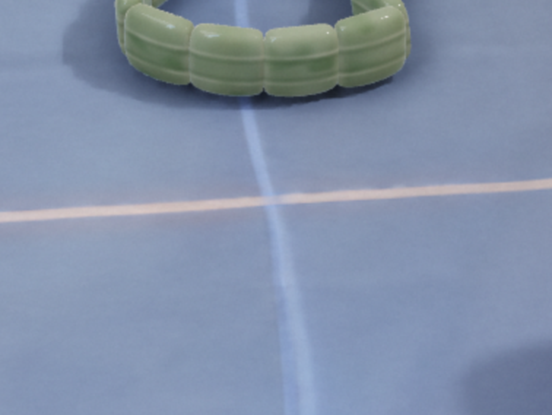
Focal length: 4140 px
(1) What is the depth value of the point at x=326, y=44?
Solution: 101.9 cm
(2) does the camera sit more than 49 cm from the green jade bracelet near x=168, y=43
Solution: yes
(3) camera to the point at x=370, y=18 distance pls
Solution: 102.2 cm
(4) need distance the green jade bracelet near x=168, y=43 to the point at x=136, y=59
Solution: 1.3 cm
(5) What's the camera depth reading for the point at x=402, y=57?
Solution: 103.2 cm
